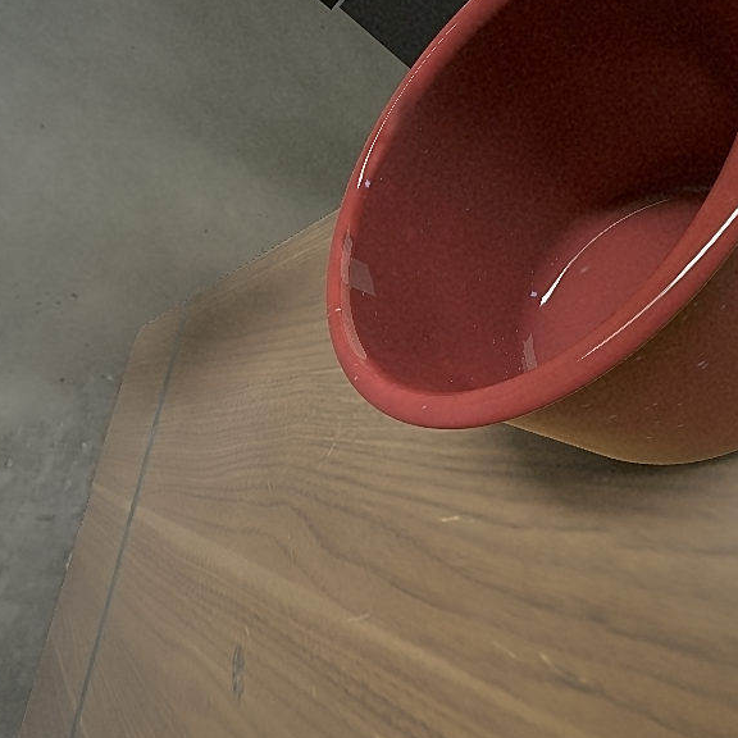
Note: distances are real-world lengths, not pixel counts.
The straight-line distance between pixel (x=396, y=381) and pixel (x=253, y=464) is 0.23 meters.
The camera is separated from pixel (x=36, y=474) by 0.62 meters.
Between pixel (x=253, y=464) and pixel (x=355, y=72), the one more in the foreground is pixel (x=253, y=464).
